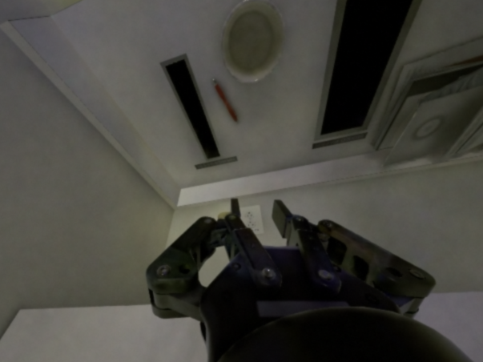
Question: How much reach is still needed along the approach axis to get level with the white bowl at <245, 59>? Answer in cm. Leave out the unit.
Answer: 31.4

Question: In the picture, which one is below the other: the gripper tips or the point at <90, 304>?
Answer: the point at <90, 304>

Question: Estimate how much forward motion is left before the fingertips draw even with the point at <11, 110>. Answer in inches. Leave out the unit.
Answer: 6.0

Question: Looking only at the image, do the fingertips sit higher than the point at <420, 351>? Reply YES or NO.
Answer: YES

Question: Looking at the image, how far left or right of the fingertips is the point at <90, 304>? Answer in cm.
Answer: 31.4 left

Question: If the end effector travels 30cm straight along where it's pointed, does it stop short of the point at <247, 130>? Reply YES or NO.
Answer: YES

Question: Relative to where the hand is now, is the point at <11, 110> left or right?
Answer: left

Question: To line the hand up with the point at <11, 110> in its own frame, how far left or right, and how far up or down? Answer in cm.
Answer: 39.2 left, then 10.7 up

